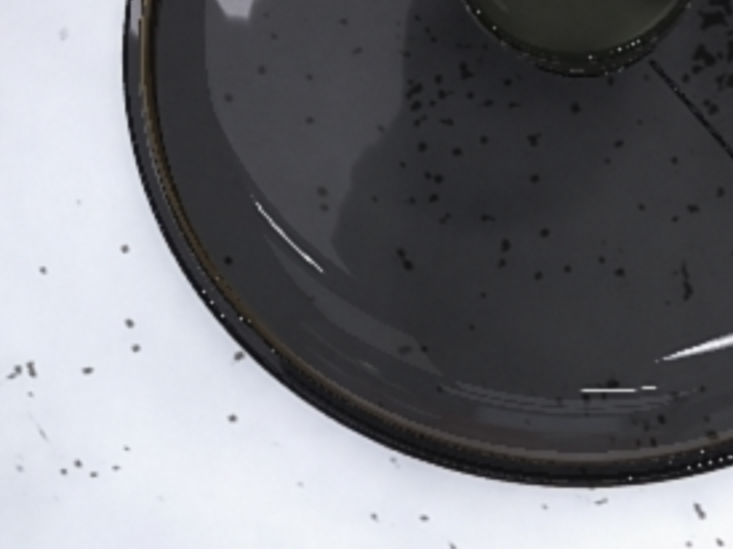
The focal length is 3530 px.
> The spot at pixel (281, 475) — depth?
The camera is 45.3 cm from the spot at pixel (281, 475).
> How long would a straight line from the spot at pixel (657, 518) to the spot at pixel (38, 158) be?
Best guess: 9.6 cm.
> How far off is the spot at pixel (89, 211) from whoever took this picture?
46.8 cm, roughly.
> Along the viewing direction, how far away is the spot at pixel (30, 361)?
Roughly 46.3 cm.
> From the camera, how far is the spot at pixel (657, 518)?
44.6 cm.
